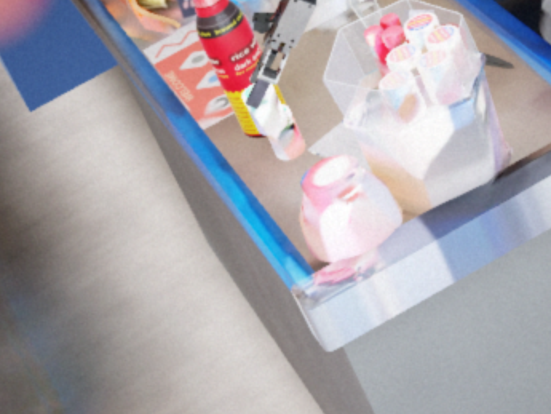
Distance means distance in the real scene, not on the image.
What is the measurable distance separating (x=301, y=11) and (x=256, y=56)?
30.3 cm

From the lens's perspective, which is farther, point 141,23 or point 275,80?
point 141,23

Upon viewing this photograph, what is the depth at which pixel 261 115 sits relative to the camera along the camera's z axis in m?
3.694

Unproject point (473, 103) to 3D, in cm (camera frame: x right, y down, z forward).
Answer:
(28.5, -15.0, 343.6)

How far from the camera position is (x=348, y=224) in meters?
3.477

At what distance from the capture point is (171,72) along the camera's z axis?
4.226 metres

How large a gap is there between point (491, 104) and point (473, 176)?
4.43 inches

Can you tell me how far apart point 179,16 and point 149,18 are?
66 mm

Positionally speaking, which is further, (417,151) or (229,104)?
(229,104)

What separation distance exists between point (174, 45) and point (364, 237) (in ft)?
3.080

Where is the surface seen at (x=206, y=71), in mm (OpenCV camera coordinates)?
(-121, -239, 4180)

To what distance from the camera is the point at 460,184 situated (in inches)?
138.13

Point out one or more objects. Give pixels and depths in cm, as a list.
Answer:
- chewing gum tub (270,120): 369.9 cm
- jar (369,218): 348.2 cm

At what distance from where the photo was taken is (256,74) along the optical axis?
12.176 ft

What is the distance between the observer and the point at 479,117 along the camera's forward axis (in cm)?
346.5

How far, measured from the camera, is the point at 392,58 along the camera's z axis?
11.250 ft

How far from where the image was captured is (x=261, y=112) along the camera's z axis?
369.0cm
